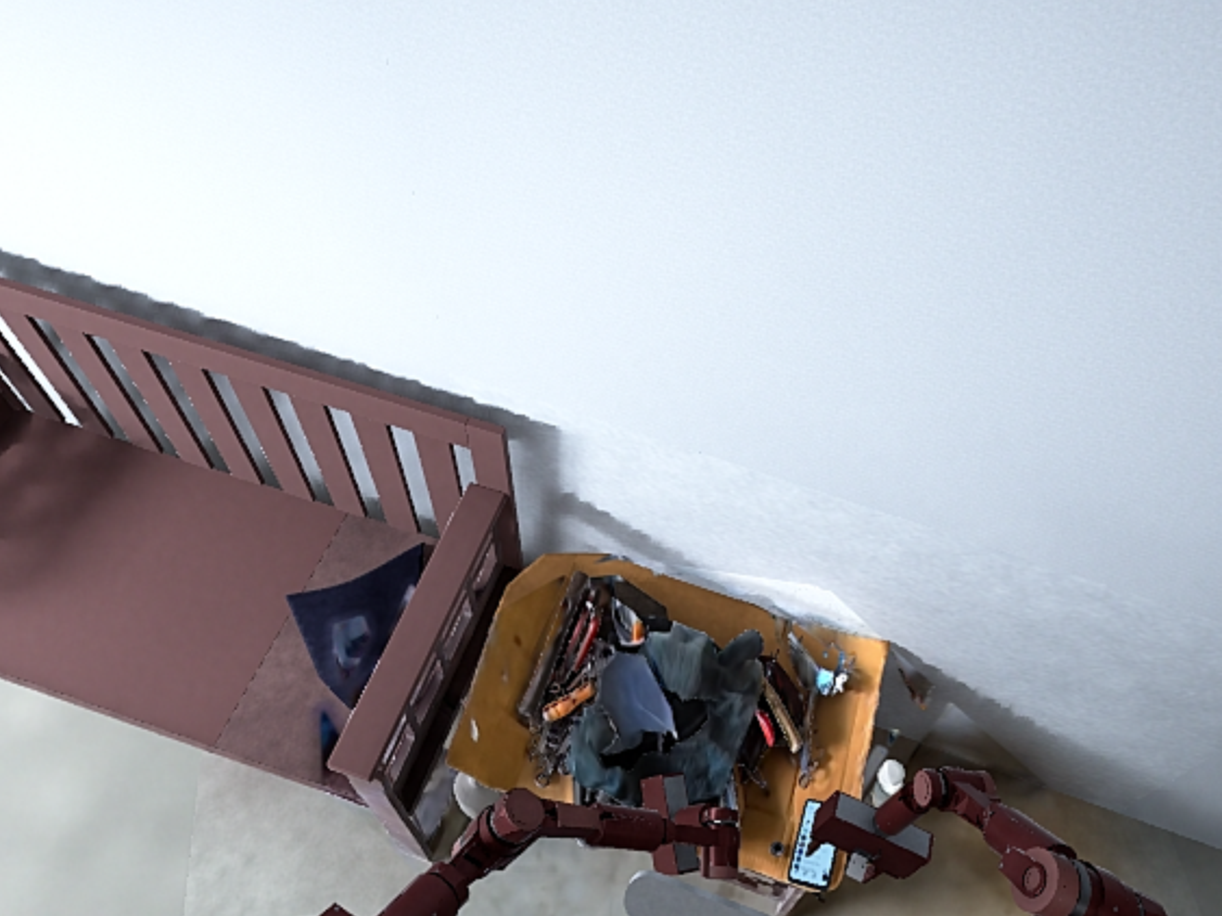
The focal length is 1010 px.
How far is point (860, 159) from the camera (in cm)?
117.4
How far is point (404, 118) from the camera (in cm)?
137.0
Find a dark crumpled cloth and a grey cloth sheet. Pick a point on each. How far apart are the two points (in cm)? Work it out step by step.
Dark crumpled cloth: at (741, 684), depth ≈ 195.7 cm
Grey cloth sheet: at (643, 710), depth ≈ 192.6 cm
Gap across the image ≈ 19.3 cm
Depth gap = 195.7 − 192.6 = 3.1 cm
Straight-line distance = √(gap across the image² + depth gap²) = √(19.3² + 3.1²) = 19.5 cm
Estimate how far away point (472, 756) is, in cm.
190.4
